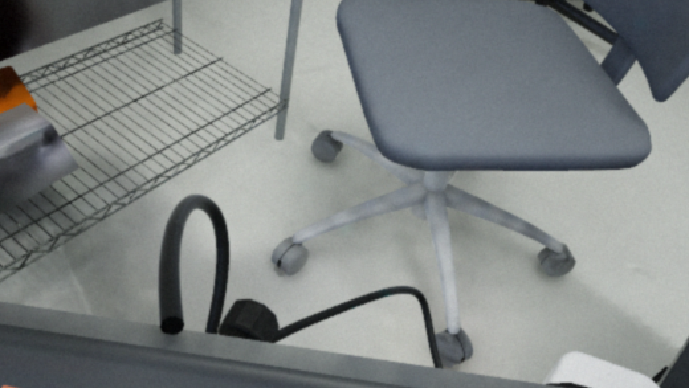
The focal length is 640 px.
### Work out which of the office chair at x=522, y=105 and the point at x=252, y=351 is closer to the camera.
The point at x=252, y=351.

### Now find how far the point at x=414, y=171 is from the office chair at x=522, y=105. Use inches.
14.6 inches.

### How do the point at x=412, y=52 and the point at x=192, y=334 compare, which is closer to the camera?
The point at x=192, y=334.

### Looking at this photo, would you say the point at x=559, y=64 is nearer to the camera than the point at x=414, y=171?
Yes.

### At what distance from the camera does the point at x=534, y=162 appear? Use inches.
39.4 inches.

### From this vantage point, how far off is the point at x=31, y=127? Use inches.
41.5 inches.

